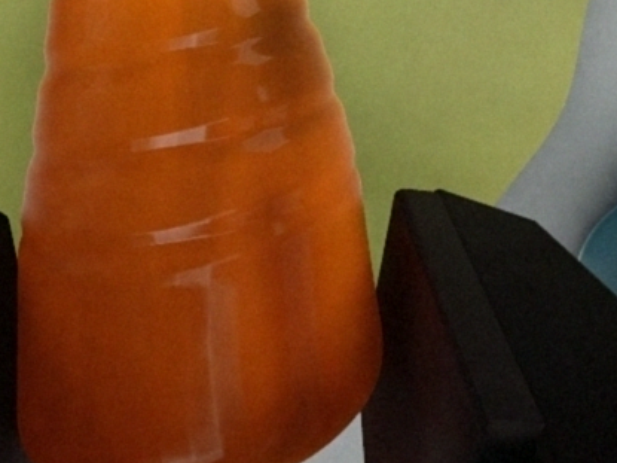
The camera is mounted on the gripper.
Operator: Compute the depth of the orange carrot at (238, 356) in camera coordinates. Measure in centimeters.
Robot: That's 6.2 cm.
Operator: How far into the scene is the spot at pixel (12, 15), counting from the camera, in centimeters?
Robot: 10.3 cm or so.
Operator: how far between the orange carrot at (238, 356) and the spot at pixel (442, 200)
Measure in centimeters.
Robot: Just about 2.6 cm.
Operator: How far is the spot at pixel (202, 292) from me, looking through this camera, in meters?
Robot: The camera is 0.061 m from the spot at pixel (202, 292).
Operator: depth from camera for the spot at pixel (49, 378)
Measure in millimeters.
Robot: 65 mm or so.
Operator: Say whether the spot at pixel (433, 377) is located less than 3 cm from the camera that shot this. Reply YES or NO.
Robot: NO
